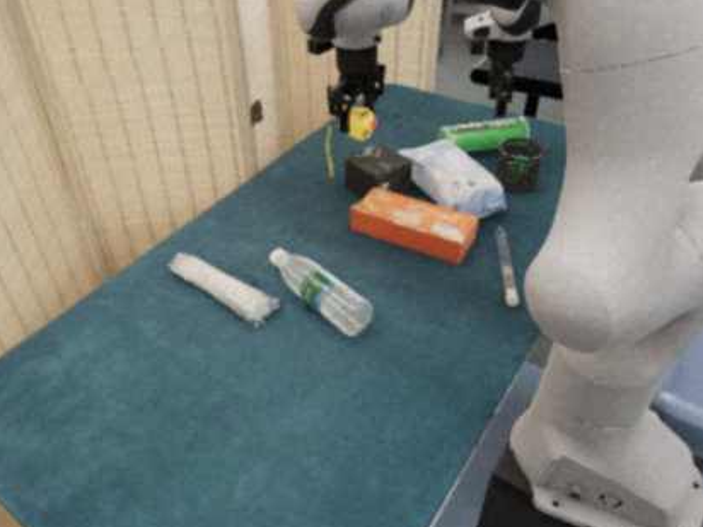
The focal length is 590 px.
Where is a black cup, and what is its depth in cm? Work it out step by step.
Pixel: (522, 188)
Opposite edges: (517, 194), (523, 138)
Size in the image = √((523 − 517)² + (194 − 138)²) = 56 px
True size ≈ 12.4 cm
Depth = focal length × true size / size in the image = 590 × 12.4 / 56 = 130.6 cm
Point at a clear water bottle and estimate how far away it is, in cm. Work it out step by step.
Pixel: (330, 294)
Opposite edges: (310, 304), (334, 276)
Size in the image = √((334 − 310)² + (304 − 276)²) = 37 px
True size ≈ 6.2 cm
Depth = focal length × true size / size in the image = 590 × 6.2 / 37 = 98.9 cm
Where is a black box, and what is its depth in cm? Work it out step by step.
Pixel: (393, 176)
Opposite edges: (344, 169), (412, 169)
Size in the image = 412 − 344 = 68 px
True size ≈ 14.3 cm
Depth = focal length × true size / size in the image = 590 × 14.3 / 68 = 124.1 cm
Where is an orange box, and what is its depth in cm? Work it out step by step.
Pixel: (429, 227)
Opposite edges: (356, 204), (472, 242)
Size in the image = √((472 − 356)² + (242 − 204)²) = 122 px
True size ≈ 23.0 cm
Depth = focal length × true size / size in the image = 590 × 23.0 / 122 = 111.2 cm
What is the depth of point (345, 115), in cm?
109.2
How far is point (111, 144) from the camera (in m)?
1.30
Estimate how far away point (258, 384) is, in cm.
91.4
